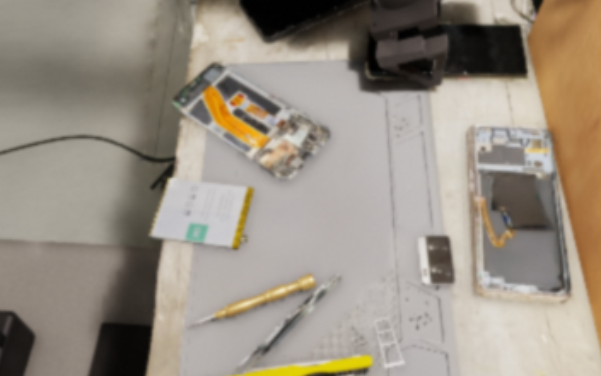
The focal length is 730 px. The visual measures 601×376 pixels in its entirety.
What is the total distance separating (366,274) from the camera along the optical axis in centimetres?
66.5

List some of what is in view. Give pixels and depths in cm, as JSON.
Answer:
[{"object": "grey repair mat", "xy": [379, 135], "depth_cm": 74.3}]

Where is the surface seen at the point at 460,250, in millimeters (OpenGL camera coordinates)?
(143, -55, -674)

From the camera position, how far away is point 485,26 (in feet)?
2.616

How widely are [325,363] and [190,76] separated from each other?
35.9 cm

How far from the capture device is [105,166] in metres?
1.438

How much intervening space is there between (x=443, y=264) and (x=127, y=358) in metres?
0.535

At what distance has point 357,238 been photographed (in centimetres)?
68.4

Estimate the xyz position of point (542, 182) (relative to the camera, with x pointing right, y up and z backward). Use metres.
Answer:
(0.226, 0.007, -0.701)

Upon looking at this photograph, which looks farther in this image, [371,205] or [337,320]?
[371,205]

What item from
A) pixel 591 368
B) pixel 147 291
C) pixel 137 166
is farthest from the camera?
pixel 137 166

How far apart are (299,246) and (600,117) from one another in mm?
283

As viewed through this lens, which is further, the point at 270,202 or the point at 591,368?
the point at 270,202

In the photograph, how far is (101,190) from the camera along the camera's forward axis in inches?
55.45

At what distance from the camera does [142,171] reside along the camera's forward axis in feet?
4.676

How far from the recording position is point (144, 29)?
5.353 feet

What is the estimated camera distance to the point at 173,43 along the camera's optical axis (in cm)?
160.3

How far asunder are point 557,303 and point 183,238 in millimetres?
335
